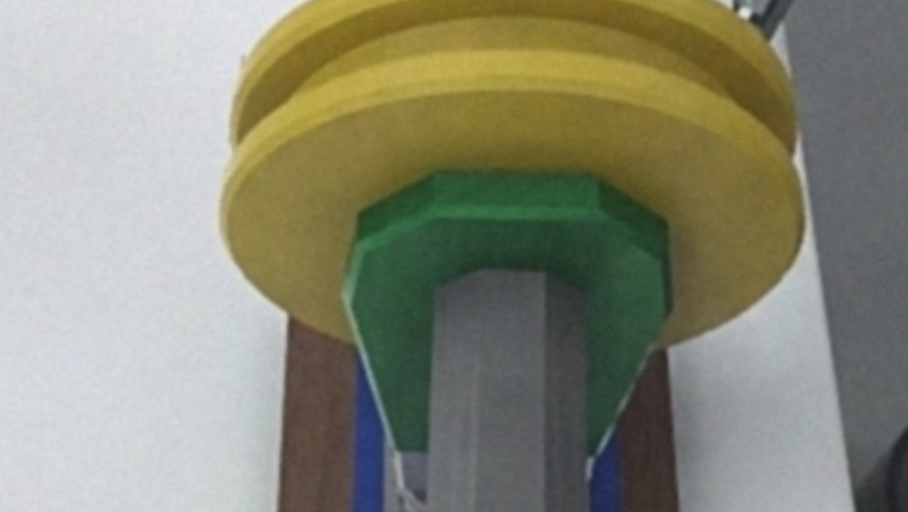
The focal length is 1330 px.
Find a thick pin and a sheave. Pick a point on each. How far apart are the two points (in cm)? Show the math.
Thick pin: at (487, 373), depth ≈ 11.6 cm
Sheave: at (477, 33), depth ≈ 11.1 cm
Gap across the image ≈ 2.8 cm
Depth gap = 11.6 - 11.1 = 0.5 cm
Total distance = √(gap across the image² + depth gap²) = √(2.8² + 0.5²) = 2.8 cm
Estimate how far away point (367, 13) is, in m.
0.112
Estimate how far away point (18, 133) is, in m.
0.334
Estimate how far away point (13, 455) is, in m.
0.299
